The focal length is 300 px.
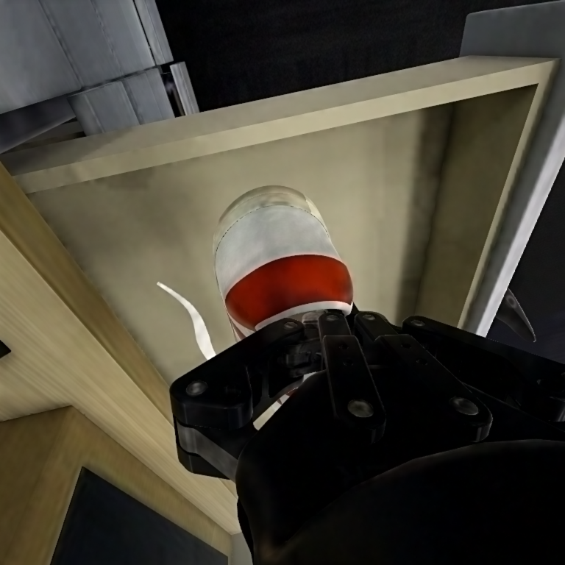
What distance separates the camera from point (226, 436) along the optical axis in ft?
0.256

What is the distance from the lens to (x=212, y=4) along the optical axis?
75.5cm

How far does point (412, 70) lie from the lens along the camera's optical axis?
0.279 metres

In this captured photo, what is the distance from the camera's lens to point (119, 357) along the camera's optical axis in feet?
0.804

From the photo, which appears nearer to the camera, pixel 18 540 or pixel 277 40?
pixel 18 540

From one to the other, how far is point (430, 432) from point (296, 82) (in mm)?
1035

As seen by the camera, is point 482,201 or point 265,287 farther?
point 482,201

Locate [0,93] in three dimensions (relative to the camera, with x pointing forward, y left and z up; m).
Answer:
(0.176, 0.168, 0.112)

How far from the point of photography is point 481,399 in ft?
0.271

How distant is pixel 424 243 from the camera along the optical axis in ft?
1.403

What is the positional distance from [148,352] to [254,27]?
87.0 cm

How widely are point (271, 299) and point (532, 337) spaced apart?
5.337 feet

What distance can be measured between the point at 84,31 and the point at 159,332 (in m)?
0.365

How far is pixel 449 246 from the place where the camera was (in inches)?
14.94

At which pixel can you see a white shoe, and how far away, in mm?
[282,274], 108 mm

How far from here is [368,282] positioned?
1.498ft

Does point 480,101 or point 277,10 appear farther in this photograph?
point 277,10

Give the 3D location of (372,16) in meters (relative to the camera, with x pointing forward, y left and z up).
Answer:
(0.822, -0.250, 0.739)
